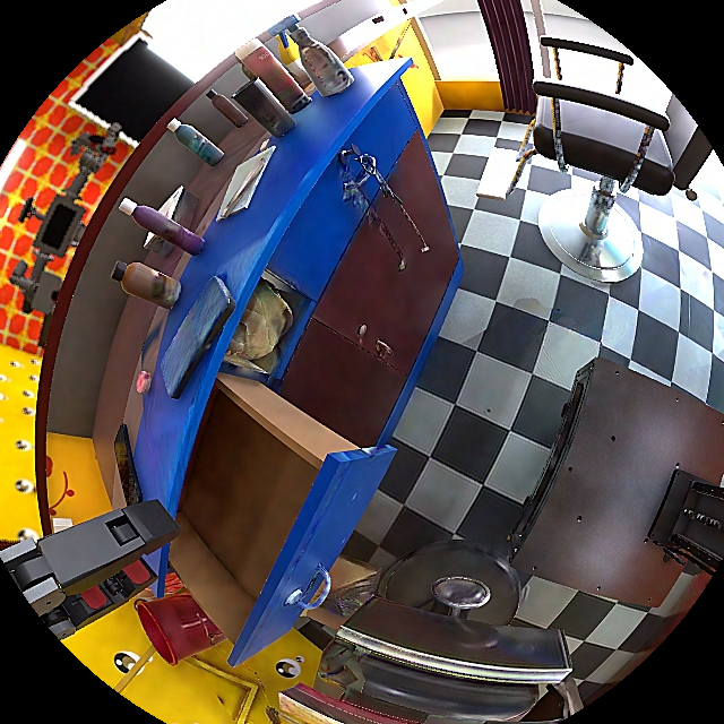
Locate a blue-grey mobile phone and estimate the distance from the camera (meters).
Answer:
[217,302], 0.294 meters

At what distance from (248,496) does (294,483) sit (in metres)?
0.110

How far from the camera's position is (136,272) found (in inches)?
12.04

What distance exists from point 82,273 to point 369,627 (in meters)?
0.995

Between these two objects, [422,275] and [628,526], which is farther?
[422,275]

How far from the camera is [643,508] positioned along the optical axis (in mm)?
343

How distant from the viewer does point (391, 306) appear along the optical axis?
27.09 inches

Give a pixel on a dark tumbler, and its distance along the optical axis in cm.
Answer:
[274, 117], 34.1 cm

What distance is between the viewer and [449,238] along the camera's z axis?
2.770 ft

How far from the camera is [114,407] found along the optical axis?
457 millimetres

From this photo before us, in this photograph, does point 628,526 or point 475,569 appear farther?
point 475,569

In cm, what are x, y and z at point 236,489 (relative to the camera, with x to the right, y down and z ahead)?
(-22.0, 22.4, 43.1)

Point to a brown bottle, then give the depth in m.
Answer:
(138, 283), 0.313 m

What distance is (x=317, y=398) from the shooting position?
57.2cm

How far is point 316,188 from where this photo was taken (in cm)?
36.0

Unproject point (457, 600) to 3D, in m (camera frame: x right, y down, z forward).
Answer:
(0.183, 0.455, 0.385)

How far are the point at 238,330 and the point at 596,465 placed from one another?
2.400ft

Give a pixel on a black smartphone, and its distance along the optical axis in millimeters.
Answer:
(123, 444), 376 millimeters

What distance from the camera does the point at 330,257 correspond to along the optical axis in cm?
45.0

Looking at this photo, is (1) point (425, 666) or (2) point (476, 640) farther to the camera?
(2) point (476, 640)

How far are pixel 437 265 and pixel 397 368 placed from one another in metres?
0.349
